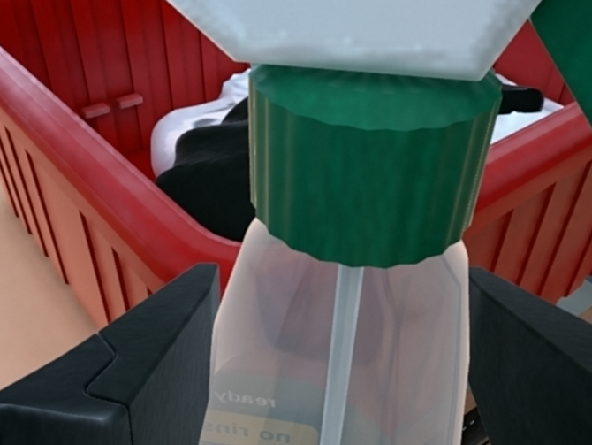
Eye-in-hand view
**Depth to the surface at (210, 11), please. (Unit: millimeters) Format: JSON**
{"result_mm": 62}

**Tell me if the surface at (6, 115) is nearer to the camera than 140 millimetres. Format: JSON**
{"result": false}

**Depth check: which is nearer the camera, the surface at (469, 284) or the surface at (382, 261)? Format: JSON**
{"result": "surface at (382, 261)"}

